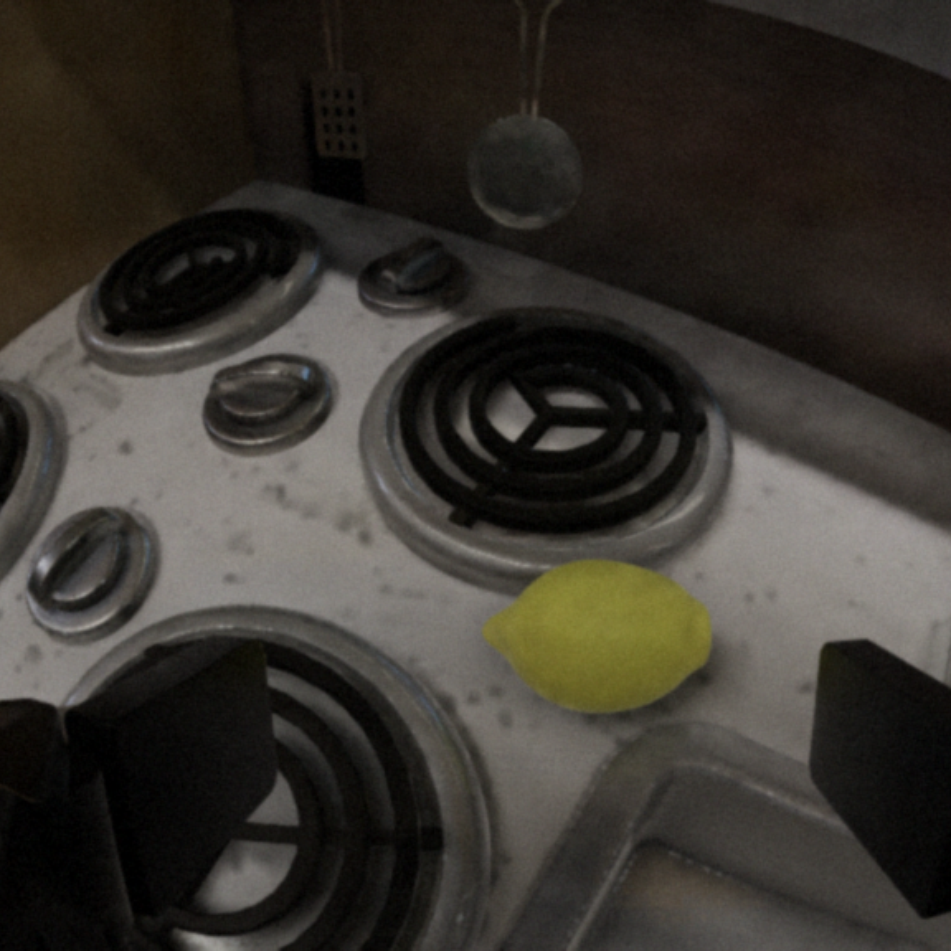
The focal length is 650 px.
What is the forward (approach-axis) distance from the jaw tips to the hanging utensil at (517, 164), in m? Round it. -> 0.13 m forward.
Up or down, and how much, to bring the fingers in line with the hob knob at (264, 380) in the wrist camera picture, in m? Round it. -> 0.06 m up in the wrist view.
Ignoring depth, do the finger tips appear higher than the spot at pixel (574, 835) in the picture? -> Yes.
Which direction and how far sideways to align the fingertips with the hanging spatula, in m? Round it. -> For the hanging spatula: 0.09 m left.
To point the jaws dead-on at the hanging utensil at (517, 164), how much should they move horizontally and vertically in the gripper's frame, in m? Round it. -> Roughly 0.01 m left and 0.14 m up.
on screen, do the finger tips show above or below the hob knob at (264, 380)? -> In the frame, the finger tips are below the hob knob at (264, 380).
